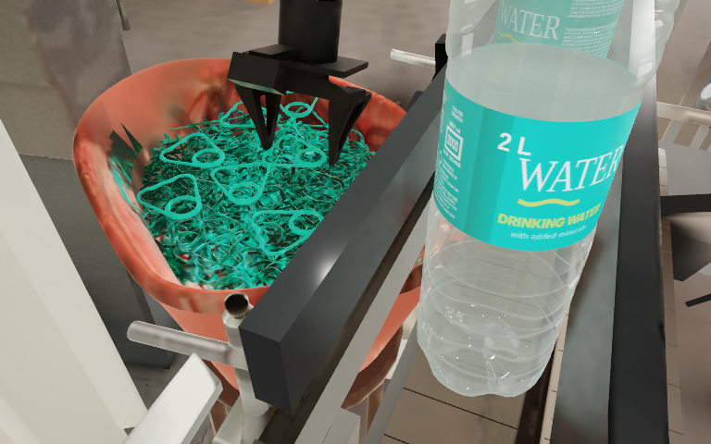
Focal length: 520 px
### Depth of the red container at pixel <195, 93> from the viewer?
0.600m from the camera.

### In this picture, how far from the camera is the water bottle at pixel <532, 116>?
Estimated at 0.221m.

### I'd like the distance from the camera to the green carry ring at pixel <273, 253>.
Somewhere near 0.436m.

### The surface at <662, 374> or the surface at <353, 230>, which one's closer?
Going with the surface at <662, 374>.

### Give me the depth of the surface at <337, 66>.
Roughly 0.474m.

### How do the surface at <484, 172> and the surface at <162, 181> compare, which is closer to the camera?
That would be the surface at <484, 172>.

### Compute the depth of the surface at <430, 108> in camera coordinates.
Approximately 0.346m.

